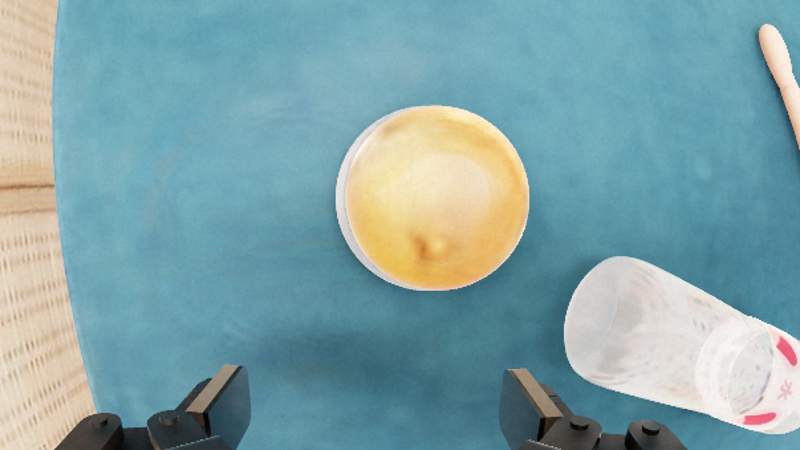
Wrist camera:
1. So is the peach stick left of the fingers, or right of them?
right
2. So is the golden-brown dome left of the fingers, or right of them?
right
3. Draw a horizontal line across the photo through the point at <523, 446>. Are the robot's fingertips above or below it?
above
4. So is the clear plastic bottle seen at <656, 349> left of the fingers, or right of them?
right
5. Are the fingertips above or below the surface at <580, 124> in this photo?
below
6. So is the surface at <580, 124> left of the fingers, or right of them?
right
